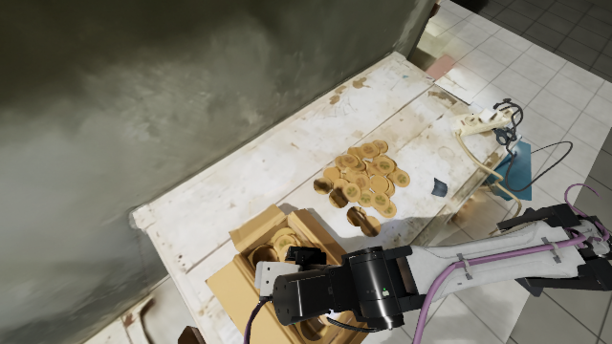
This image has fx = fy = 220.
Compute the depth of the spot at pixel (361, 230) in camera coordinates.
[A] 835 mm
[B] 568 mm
[B]
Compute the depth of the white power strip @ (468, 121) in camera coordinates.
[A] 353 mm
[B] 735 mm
[B]
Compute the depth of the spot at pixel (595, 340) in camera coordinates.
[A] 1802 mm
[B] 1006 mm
[B]
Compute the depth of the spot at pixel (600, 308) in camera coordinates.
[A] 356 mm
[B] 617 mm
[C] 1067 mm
[C]
